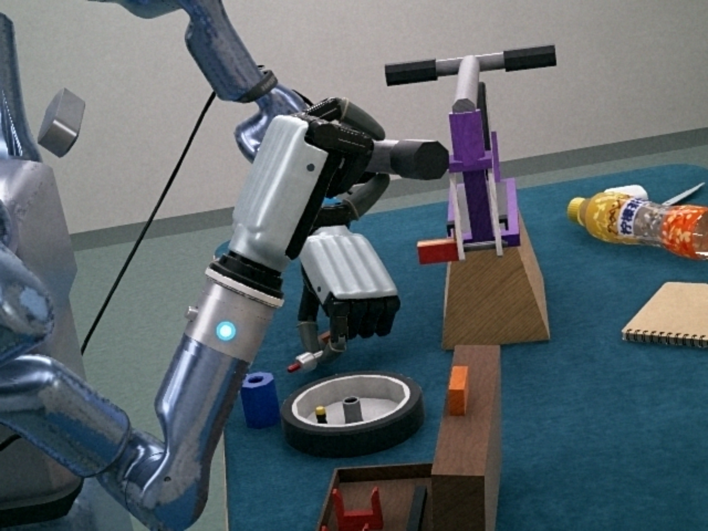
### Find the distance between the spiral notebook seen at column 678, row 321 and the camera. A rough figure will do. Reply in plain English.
The spiral notebook seen at column 678, row 321 sits about 1.6 m away.

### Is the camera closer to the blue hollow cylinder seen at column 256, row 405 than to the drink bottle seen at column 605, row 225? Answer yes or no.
Yes

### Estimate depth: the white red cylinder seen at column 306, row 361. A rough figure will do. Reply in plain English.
1.6 m or so.

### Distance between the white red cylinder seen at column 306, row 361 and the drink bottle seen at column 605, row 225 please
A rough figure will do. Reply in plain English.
roughly 0.5 m

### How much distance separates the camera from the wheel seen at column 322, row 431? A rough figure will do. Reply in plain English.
Approximately 1.4 m.

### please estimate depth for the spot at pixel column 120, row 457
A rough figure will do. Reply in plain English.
The depth is 1.1 m.

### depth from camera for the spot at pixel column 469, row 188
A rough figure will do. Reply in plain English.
The spot at pixel column 469, row 188 sits about 1.6 m away.

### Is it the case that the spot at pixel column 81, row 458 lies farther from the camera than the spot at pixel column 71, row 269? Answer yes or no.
No

